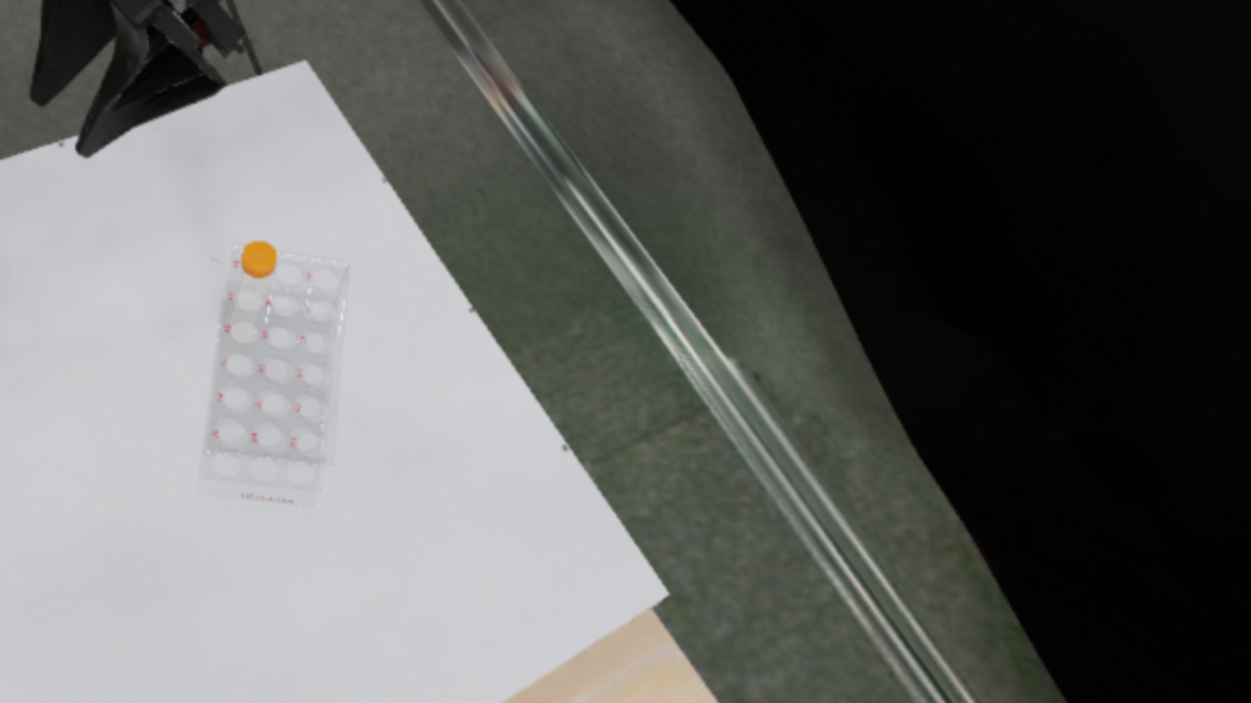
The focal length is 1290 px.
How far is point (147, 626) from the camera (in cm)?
77.4
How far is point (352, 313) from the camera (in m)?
0.92
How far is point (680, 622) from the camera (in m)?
1.64
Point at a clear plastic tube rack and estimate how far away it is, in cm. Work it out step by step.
Position in the image: (242, 451)
Opposite edges: (261, 508), (294, 252)
Apparent size = sqrt((294 - 261)^2 + (508 - 252)^2) = 258 px
Real size ≈ 16.7 cm
Depth = focal length * real size / apparent size = 1290 * 16.7 / 258 = 83.5 cm
